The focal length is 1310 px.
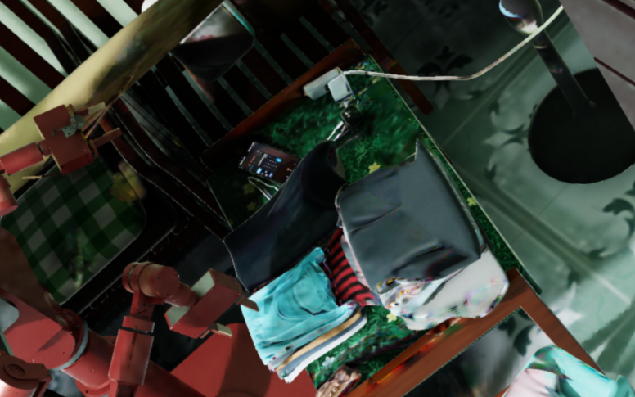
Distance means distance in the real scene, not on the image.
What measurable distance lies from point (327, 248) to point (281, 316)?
178 mm

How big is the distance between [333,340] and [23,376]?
803 mm

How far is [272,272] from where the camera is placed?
9.388ft

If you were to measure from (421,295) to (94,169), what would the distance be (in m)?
1.133

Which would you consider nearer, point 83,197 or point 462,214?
point 462,214

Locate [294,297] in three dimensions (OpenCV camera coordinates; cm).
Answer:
(-4.7, 20.8, 276.1)

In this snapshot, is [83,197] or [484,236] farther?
[83,197]

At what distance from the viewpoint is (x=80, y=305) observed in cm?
339.0

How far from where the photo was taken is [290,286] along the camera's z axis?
9.174 feet

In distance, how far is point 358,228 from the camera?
265.7 centimetres

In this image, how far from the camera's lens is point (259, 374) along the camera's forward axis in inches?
124.84

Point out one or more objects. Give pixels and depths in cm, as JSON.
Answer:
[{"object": "black folded cloth", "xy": [314, 206], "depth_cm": 286.6}, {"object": "dark grey cloth", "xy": [389, 260], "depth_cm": 258.0}, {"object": "light blue shirt", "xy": [293, 305], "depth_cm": 275.4}]

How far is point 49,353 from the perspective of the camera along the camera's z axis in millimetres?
2556

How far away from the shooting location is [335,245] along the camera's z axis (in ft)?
9.133

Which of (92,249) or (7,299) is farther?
(92,249)

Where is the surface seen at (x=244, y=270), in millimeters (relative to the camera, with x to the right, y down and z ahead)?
(-161, 159, 2906)

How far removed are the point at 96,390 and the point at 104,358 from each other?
82mm

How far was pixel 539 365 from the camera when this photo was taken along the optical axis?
259.2 cm
